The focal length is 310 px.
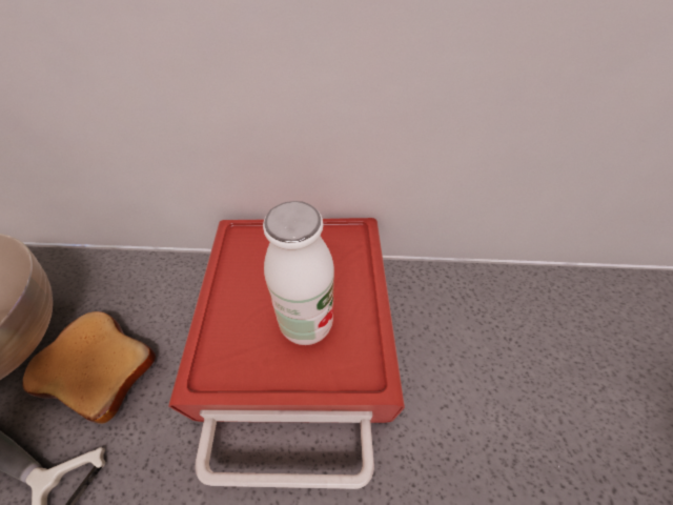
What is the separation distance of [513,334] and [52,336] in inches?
21.72

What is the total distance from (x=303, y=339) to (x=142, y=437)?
20.0 cm

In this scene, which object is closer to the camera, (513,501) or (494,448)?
(513,501)

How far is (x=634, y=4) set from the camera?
8.74 inches

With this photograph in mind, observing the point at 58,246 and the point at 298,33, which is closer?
the point at 298,33

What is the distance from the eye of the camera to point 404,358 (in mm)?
359

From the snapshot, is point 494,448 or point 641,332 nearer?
point 494,448

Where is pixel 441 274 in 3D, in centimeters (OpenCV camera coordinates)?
(13.7, 2.9, 43.0)

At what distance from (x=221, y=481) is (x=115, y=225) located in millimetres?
344

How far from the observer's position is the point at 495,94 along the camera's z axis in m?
0.27

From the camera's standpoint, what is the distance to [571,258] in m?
0.44

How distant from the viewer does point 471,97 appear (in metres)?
0.27

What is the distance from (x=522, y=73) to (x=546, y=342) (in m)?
0.29

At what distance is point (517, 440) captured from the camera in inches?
12.39

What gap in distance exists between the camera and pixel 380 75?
256 millimetres

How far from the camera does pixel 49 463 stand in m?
0.28

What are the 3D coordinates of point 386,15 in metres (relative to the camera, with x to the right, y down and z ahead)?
(0.034, -0.167, 0.224)
